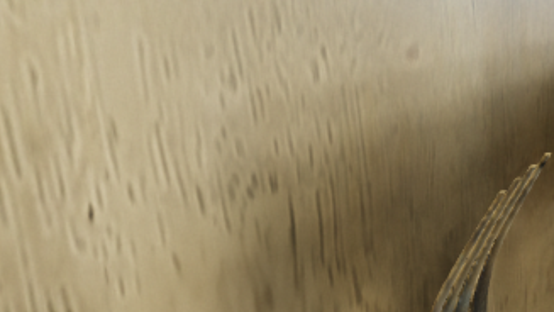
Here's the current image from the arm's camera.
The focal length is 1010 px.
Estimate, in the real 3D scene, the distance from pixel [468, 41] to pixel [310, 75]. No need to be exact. 2 inches
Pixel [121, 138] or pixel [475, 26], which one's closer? pixel [121, 138]
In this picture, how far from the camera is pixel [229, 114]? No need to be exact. 6 inches
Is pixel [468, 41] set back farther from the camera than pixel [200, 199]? yep
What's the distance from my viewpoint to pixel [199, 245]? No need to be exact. 6 inches
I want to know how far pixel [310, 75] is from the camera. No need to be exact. 6 inches
